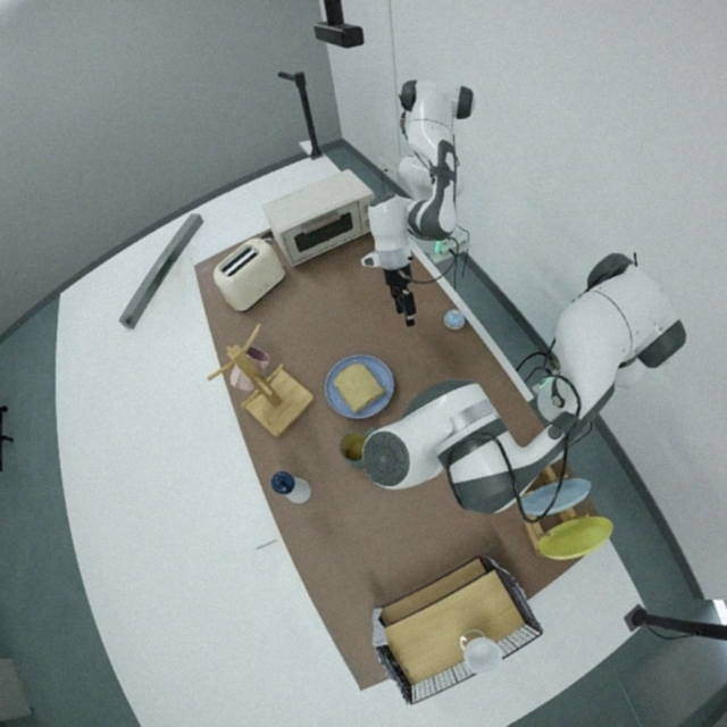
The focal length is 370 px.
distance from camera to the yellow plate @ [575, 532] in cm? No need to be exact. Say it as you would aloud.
Seventy-three centimetres

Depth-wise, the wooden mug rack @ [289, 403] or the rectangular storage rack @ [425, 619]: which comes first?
The rectangular storage rack

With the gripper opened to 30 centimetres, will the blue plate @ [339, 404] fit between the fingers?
Yep

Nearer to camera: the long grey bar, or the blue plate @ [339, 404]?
The blue plate

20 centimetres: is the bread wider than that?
Nope

